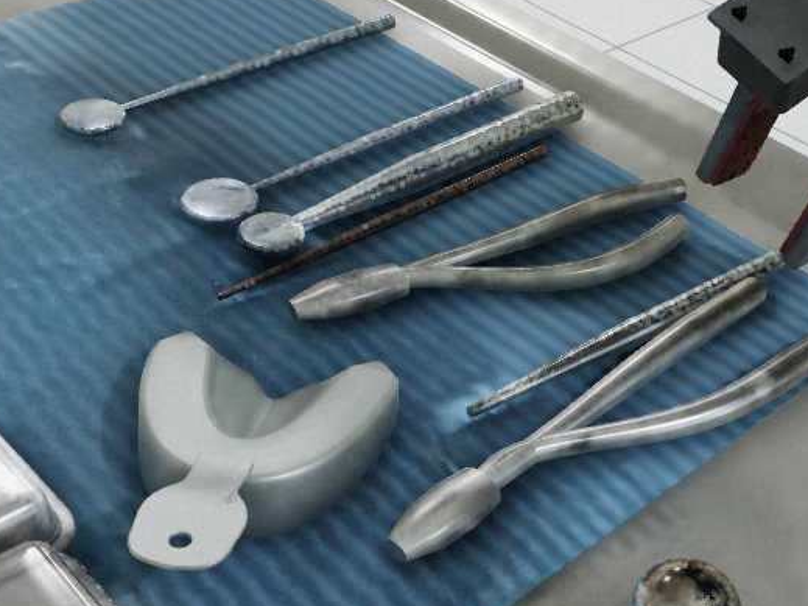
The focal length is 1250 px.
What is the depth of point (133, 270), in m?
0.37
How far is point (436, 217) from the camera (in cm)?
40.3
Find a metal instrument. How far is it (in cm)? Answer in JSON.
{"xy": [536, 122], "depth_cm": 43.9}
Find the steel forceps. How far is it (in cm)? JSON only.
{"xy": [612, 203], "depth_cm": 40.5}
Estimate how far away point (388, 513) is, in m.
0.30
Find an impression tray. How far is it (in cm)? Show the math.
Position in the image: (298, 455)
Endpoints: (138, 444), (361, 478)
Apparent size = √((361 - 138)² + (478 - 444)²) = 226 px
Actual size ≈ 5.3 cm
Depth = focal length · actual size / apparent size = 1250 · 5.3 / 226 = 29.3 cm
